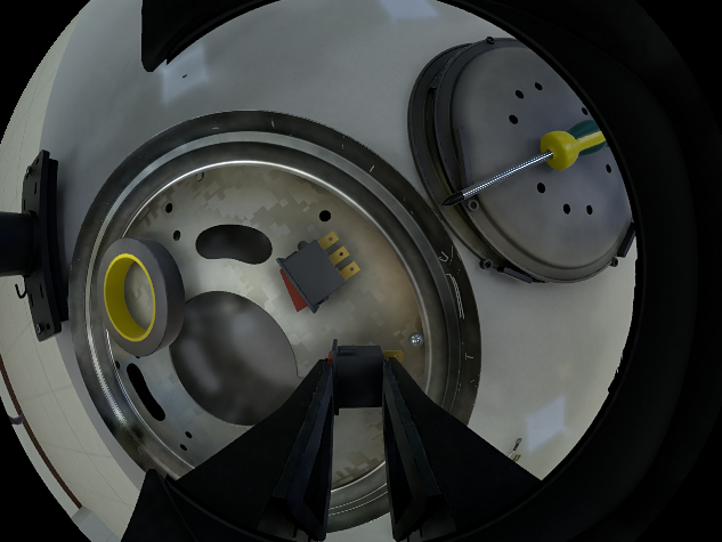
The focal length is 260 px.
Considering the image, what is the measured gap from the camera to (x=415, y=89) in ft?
0.514

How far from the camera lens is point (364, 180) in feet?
0.356

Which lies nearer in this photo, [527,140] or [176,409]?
[176,409]

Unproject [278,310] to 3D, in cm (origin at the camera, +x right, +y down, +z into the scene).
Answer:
(-4.0, 1.9, 12.3)

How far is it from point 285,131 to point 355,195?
0.144ft

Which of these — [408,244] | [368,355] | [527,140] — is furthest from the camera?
[527,140]

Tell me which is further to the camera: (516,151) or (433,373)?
(516,151)

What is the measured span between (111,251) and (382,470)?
202mm

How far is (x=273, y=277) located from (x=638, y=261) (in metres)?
0.127

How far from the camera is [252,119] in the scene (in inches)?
3.80

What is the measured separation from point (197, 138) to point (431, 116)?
0.146m

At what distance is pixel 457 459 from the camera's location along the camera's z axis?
0.038 meters

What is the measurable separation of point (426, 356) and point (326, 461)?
0.073 m

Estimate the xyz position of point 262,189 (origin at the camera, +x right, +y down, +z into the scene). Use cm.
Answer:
(-4.8, -4.0, 12.0)

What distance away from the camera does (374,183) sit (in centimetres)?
10.8

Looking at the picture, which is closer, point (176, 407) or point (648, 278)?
point (648, 278)

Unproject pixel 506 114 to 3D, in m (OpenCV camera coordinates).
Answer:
(0.103, -0.110, 0.144)

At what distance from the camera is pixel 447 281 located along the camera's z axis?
4.35 inches

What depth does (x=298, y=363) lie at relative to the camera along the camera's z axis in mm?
124

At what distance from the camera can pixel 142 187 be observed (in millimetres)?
108

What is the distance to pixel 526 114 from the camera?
14.3cm

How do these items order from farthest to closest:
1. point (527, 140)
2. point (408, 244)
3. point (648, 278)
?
point (527, 140)
point (408, 244)
point (648, 278)

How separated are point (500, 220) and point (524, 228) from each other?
19mm
